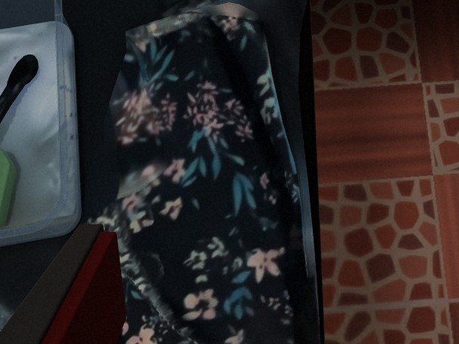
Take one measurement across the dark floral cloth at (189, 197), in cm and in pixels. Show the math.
Physical size: about 15.5 cm
Opposite edges: (80, 222), (296, 173)
Apparent size = sqrt((296 - 80)^2 + (222 - 173)^2) = 221 px
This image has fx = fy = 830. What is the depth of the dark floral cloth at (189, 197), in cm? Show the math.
Depth = focal length * physical size / apparent size = 830 * 15.5 / 221 = 58.2 cm
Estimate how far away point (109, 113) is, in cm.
62.4
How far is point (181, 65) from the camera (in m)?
0.623
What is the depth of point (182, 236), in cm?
57.8
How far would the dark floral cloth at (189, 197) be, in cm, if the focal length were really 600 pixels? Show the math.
Depth = focal length * physical size / apparent size = 600 * 15.5 / 221 = 42.1 cm
